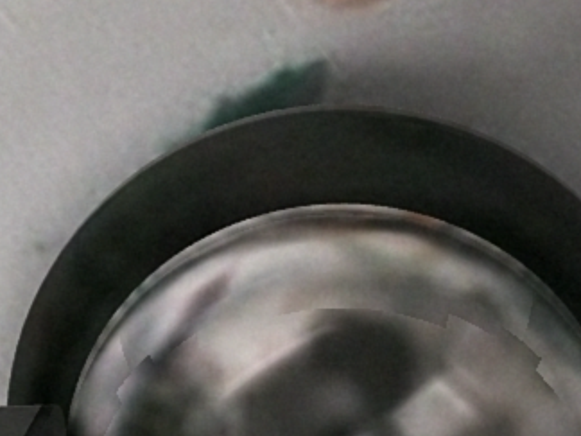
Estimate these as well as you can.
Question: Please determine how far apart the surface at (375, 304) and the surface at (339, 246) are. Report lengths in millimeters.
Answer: I get 8 mm.

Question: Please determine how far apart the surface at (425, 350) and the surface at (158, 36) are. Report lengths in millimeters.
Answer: I get 67 mm.

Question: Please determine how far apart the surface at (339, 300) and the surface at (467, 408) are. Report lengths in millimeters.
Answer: I get 17 mm.

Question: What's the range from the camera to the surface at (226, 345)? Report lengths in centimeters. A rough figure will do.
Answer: About 13 cm from the camera.

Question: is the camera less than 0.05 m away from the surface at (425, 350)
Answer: Nope

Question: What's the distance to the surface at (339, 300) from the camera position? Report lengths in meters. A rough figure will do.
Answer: It's roughly 0.13 m from the lens.

